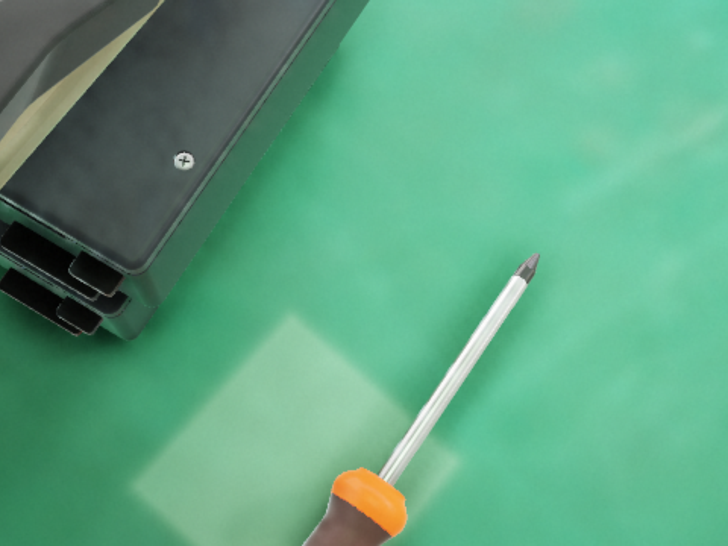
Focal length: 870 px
The orange screwdriver seen at (369, 514) appears at a camera distance of 19.9 cm.
The point at (577, 254) appears at a camera distance of 24.2 cm.
The point at (467, 20) appears at a camera distance of 25.8 cm.
The small dark box seen at (103, 273) appears at a camera distance of 16.8 cm.
The point at (439, 237) appears at a camera distance of 23.9 cm.
The point at (320, 417) appears at a camera distance of 22.3 cm.
The camera is separated from the point at (94, 493) by 21.2 cm.
